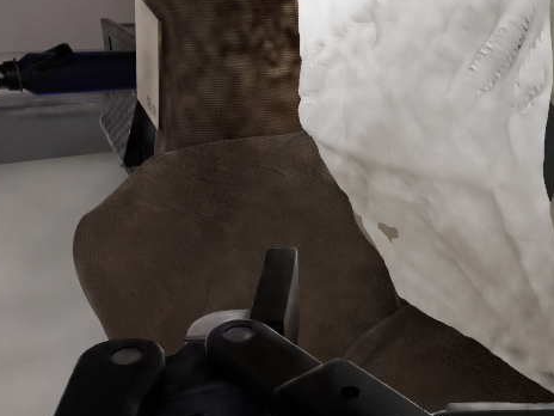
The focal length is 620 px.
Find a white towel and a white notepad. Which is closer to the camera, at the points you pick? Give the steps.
White towel: pixel (466, 30), depth ≈ 24.1 cm
White notepad: pixel (152, 44), depth ≈ 99.4 cm
Compare the depths: 24.1 < 99.4
Answer: white towel
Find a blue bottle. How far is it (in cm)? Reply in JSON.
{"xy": [49, 68], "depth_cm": 129.2}
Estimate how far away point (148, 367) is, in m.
0.102
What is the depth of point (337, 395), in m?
0.089
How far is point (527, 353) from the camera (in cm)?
30.9
